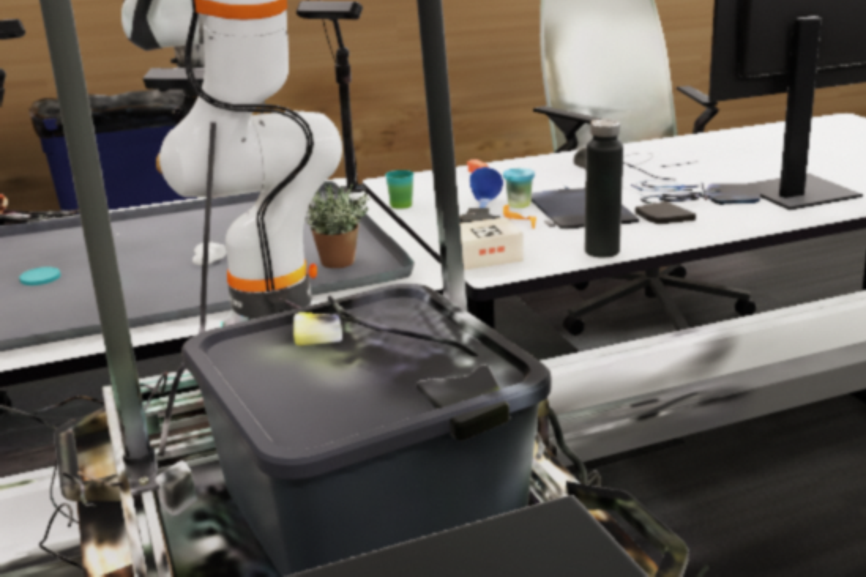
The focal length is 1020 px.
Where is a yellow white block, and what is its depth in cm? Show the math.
Pixel: (316, 323)
Endpoints: (293, 328), (342, 328)
Size in pixels = 342 − 293 = 49 px
Actual size ≈ 6.3 cm
Distance = focal length × actual size ÷ size in pixels = 1020 × 6.3 ÷ 49 = 131.1 cm
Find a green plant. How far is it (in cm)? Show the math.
Pixel: (339, 218)
Endpoints: (322, 264), (343, 189)
Size in pixels = √((343 − 322)² + (264 − 189)²) = 78 px
Actual size ≈ 15.7 cm
Distance = focal length × actual size ÷ size in pixels = 1020 × 15.7 ÷ 78 = 205.3 cm
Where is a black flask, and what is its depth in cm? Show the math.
Pixel: (597, 221)
Endpoints: (602, 258), (604, 137)
Size in pixels = √((604 − 602)² + (258 − 137)²) = 121 px
Actual size ≈ 24.2 cm
Distance = focal length × actual size ÷ size in pixels = 1020 × 24.2 ÷ 121 = 204.0 cm
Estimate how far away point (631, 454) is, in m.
2.73
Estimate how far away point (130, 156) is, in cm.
337.7
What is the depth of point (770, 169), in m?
2.57
